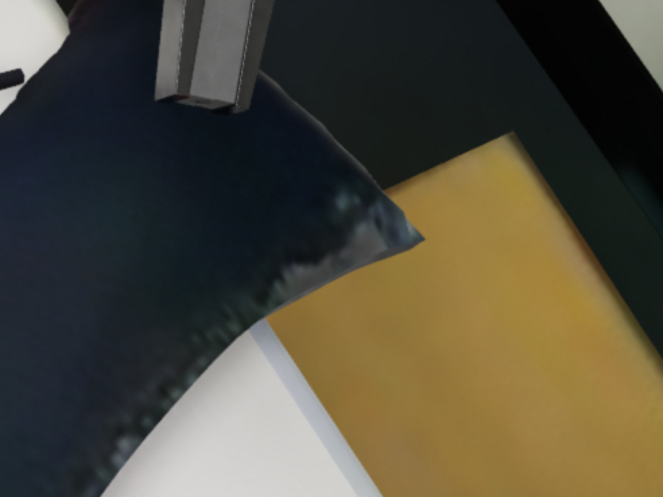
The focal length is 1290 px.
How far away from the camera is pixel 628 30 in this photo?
167.7 cm

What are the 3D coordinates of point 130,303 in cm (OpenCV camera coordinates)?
(-5.8, 1.6, 36.8)

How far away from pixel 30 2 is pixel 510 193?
46.2 centimetres

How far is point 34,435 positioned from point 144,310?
0.05 meters

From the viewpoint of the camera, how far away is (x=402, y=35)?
1.65 metres

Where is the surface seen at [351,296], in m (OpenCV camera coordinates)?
(0.011, 0.027, 0.720)

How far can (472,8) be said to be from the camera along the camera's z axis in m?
1.75

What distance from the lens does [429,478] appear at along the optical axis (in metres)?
0.70

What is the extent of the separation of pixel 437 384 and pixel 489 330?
59mm

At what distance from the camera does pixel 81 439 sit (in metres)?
0.34

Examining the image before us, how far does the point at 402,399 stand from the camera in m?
0.71

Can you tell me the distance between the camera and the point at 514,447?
740 mm

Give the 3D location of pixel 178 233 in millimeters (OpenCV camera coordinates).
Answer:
(-46, -5, 389)

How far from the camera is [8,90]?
40.1cm

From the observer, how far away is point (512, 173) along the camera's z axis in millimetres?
836
